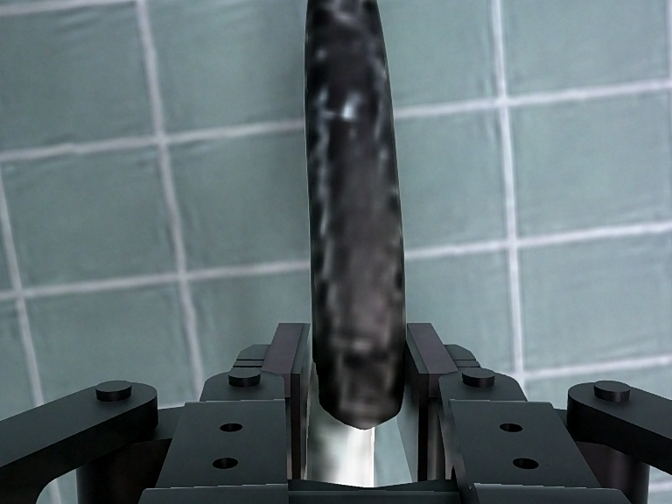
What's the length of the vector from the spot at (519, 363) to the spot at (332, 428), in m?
About 0.093 metres.
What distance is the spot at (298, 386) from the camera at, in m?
About 0.117 metres.
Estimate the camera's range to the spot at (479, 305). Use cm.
About 20.7 centimetres.
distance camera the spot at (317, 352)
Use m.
About 0.136 metres.
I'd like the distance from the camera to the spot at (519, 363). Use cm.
About 21.0 centimetres.
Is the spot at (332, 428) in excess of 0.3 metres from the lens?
No.
